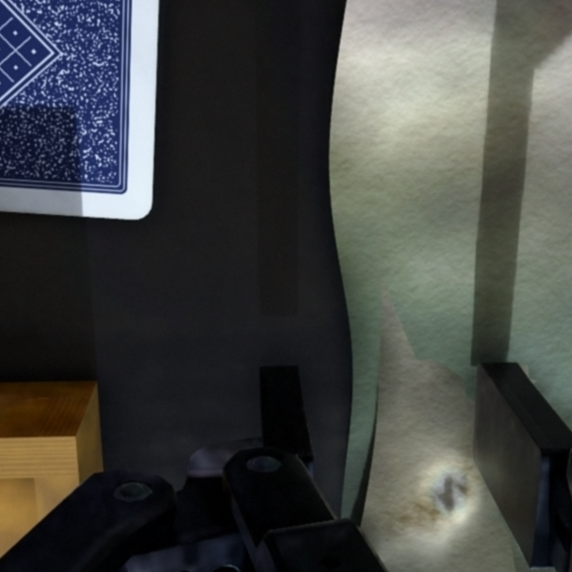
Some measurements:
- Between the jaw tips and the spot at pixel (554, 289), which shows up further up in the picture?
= the spot at pixel (554, 289)
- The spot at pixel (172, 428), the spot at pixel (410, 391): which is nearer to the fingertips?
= spot at pixel (410, 391)
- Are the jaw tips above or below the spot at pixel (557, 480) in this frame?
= above
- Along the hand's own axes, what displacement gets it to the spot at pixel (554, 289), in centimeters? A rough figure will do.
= right by 3 / up by 2 / forward by 1
